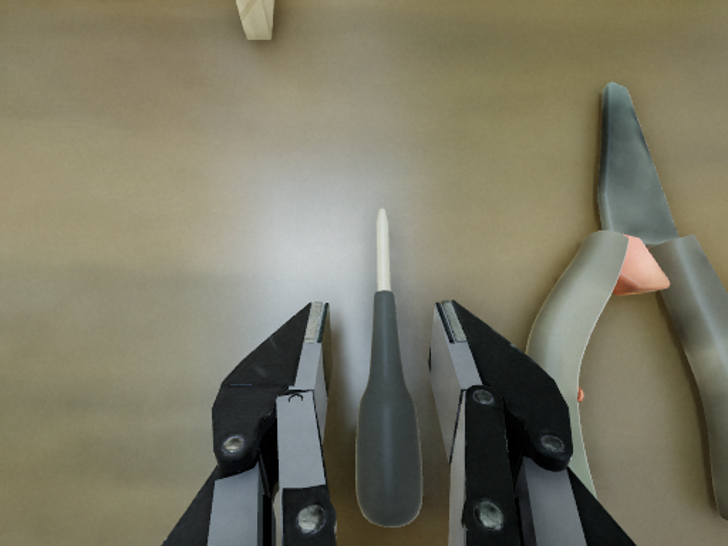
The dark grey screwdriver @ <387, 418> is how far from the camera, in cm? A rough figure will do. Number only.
12
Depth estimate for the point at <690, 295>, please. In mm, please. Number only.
129
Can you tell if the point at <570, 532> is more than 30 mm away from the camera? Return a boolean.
true
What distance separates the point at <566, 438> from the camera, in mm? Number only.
75
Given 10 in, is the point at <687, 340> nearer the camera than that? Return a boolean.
true
